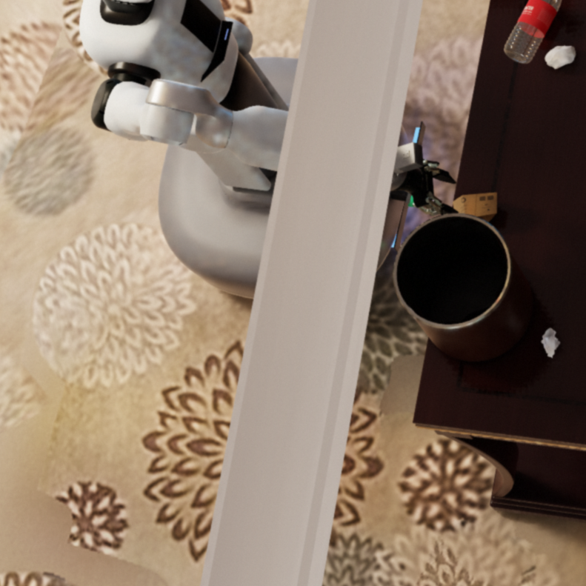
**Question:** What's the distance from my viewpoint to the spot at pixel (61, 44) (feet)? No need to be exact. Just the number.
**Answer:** 19

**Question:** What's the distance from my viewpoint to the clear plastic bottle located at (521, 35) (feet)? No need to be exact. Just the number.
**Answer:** 15

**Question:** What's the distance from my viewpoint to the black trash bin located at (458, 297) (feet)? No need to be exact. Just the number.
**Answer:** 15

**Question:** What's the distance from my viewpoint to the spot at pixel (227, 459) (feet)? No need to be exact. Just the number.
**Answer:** 8

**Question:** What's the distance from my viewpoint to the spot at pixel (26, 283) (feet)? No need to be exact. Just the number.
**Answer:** 19

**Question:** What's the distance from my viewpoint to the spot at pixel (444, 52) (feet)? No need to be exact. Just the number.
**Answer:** 18

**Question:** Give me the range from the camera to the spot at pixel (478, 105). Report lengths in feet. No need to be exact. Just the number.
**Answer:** 15

